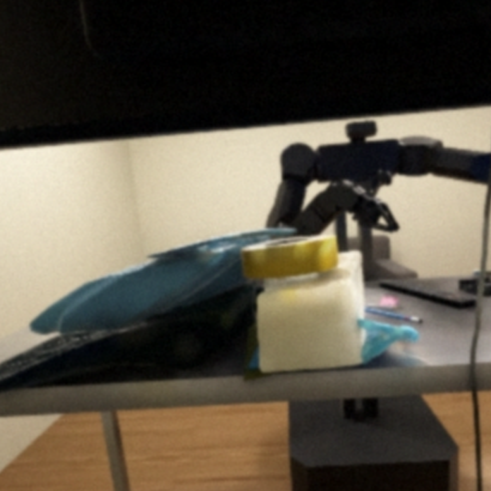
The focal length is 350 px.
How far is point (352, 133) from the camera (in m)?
1.074
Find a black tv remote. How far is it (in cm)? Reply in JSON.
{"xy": [419, 294], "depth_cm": 72.5}
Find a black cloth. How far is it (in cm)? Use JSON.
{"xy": [224, 318], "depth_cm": 54.2}
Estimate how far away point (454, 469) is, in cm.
121.7
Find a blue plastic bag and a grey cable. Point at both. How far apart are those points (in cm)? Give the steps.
Blue plastic bag: at (385, 335), depth ≈ 42.6 cm
Grey cable: at (484, 246), depth ≈ 40.8 cm
Offset in the image plane ≈ 15.5 cm
Depth offset = 42.6 - 40.8 = 1.8 cm
Distance = √(offset in the image plane² + depth offset²) = √(15.5² + 1.8²) = 15.6 cm
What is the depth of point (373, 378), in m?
0.442
